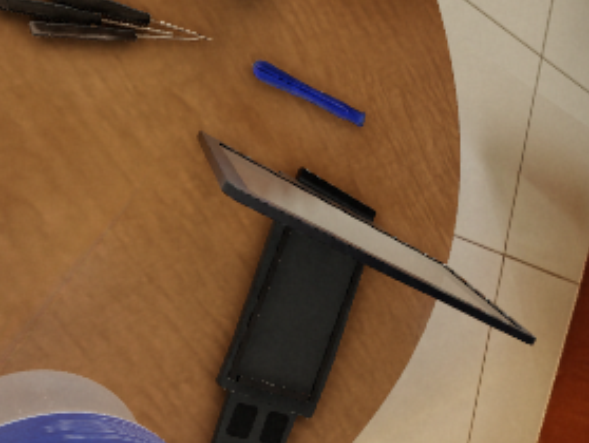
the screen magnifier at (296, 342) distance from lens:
37.8 centimeters
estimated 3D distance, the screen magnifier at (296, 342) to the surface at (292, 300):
2.8 centimeters
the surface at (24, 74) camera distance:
34.6 centimeters
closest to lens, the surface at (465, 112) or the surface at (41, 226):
the surface at (41, 226)
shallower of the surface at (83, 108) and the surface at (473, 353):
the surface at (83, 108)
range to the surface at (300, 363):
37.7 centimeters
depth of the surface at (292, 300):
37.9 centimeters
